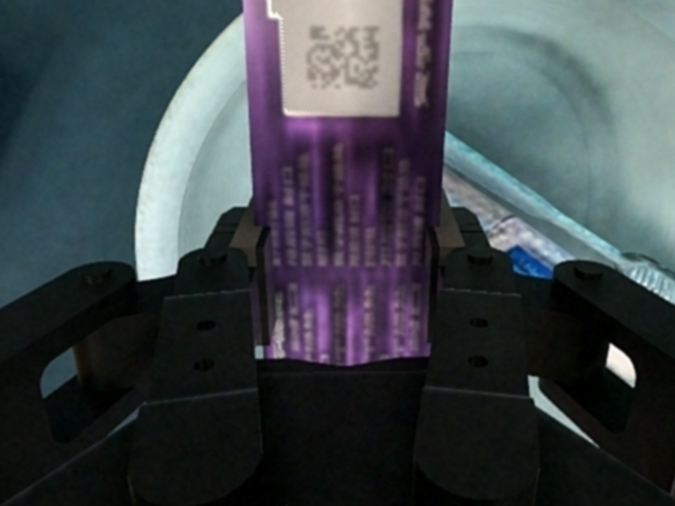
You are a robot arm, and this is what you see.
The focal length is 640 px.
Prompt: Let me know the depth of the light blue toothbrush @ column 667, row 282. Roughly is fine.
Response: The estimated depth of the light blue toothbrush @ column 667, row 282 from the camera is 27 centimetres.

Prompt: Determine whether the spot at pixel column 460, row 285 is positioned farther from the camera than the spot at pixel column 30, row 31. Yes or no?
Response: No.

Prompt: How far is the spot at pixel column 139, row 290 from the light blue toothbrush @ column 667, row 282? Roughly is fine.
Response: The distance of the spot at pixel column 139, row 290 from the light blue toothbrush @ column 667, row 282 is about 24 centimetres.

